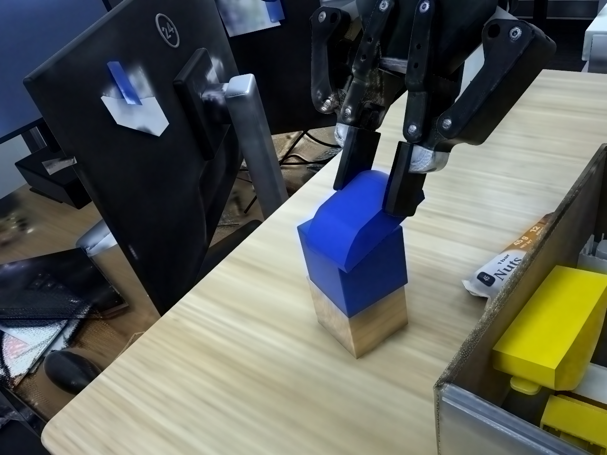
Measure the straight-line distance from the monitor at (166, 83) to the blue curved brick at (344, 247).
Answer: Just about 0.473 metres.
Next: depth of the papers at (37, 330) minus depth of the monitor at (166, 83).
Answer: By about 0.269 metres.
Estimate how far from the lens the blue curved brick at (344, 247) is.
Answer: The blue curved brick at (344, 247) sits about 0.280 metres away.
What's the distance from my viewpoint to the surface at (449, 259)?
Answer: Roughly 0.459 metres from the viewpoint.
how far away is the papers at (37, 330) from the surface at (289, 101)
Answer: They're about 0.625 metres apart.
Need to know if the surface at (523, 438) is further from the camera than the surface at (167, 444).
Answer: No
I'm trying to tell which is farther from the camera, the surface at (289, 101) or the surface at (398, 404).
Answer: The surface at (289, 101) is the farther one.
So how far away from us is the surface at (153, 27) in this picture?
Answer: Depth: 0.675 metres.
